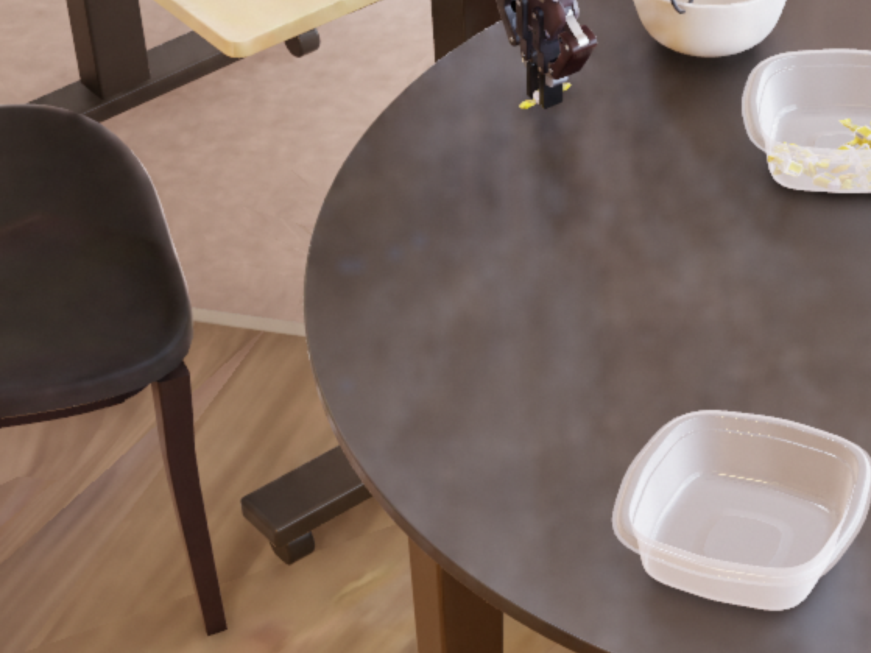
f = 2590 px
Do you think the chair at <63, 173> or the clear plastic container at <820, 98> is closer to the camera?
Answer:
clear plastic container
What is the width of the empty clear plastic container at <698, 469>, in m? Just the number.
Answer:
0.18
The empty clear plastic container at <698, 469> is how far from the camera, in m? Just the number.
Answer:
1.98
What is the distance between the chair at <63, 173> and the clear plastic container at <820, 98>, measured point to point, in m? Just the number.
Answer:
0.91
